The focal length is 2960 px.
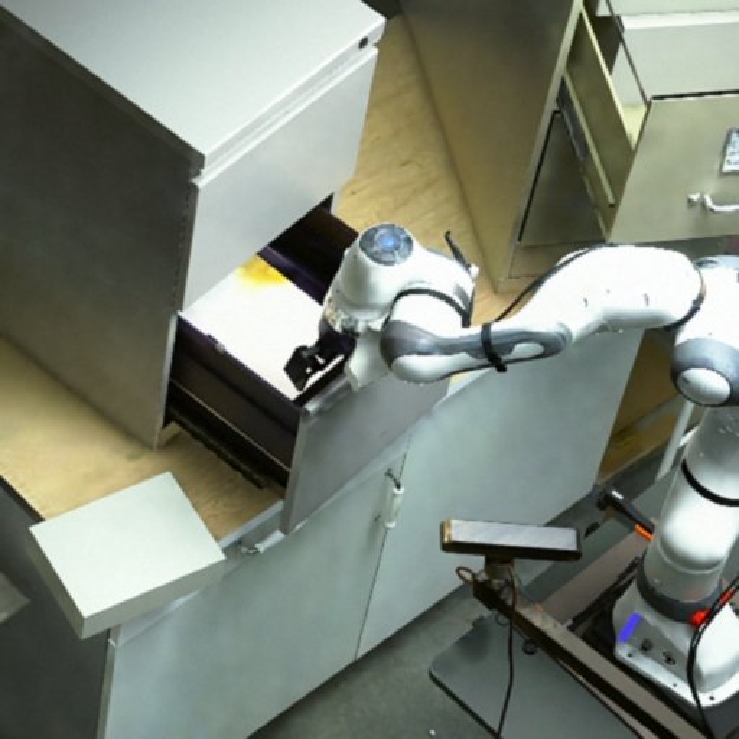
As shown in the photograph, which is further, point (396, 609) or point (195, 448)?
point (396, 609)

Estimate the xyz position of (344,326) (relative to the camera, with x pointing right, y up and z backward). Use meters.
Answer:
(-0.034, 0.058, -3.995)

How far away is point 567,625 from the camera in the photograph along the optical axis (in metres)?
4.357

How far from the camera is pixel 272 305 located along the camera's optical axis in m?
4.445

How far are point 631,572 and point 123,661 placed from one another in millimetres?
778

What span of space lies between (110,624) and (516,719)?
23.62 inches

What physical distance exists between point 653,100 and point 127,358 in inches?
34.84

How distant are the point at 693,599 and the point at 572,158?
2.383 feet

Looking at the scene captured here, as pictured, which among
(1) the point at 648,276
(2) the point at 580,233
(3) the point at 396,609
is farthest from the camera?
(3) the point at 396,609

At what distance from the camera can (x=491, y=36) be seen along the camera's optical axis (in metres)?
4.622

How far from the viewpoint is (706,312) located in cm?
379.5

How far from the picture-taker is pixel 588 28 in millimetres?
4250

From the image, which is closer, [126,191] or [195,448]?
[126,191]

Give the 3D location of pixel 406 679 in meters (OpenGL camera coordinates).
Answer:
(0.066, -0.557, -5.318)

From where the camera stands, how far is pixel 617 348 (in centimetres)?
509.3

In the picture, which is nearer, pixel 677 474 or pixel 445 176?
pixel 677 474

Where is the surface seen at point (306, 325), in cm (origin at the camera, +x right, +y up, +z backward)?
(-9.4, 6.6, -443.0)

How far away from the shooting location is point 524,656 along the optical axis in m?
4.337

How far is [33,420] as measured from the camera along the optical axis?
445.7 cm

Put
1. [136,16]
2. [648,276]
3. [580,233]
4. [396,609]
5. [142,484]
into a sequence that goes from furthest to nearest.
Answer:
1. [396,609]
2. [580,233]
3. [142,484]
4. [136,16]
5. [648,276]

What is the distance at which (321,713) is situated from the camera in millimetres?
5248

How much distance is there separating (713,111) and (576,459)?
1.380 meters

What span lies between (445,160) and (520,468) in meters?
0.588
